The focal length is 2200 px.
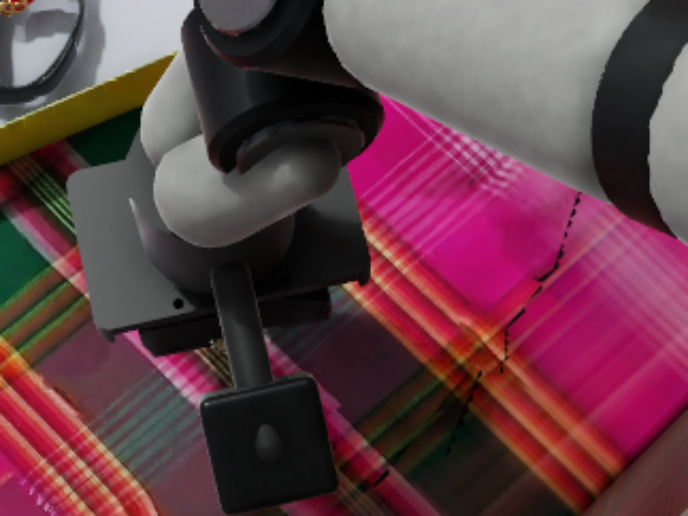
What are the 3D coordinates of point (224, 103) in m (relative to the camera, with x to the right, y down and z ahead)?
(-0.037, -0.048, 0.687)

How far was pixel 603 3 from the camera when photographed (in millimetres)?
538

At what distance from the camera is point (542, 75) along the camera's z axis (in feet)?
1.79

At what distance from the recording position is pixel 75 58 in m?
0.94

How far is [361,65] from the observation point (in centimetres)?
61.4

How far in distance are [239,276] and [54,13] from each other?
0.24 metres

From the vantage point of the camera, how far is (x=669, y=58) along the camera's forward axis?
20.22 inches

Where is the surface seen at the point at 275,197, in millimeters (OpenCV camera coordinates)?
(-22, -19, 700)

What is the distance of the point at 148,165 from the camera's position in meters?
0.76

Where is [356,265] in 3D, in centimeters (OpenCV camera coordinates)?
(0.4, 0.3, 79.2)

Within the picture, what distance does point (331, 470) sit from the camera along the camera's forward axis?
0.76 m

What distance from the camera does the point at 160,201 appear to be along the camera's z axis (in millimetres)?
738

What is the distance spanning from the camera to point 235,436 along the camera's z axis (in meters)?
0.75
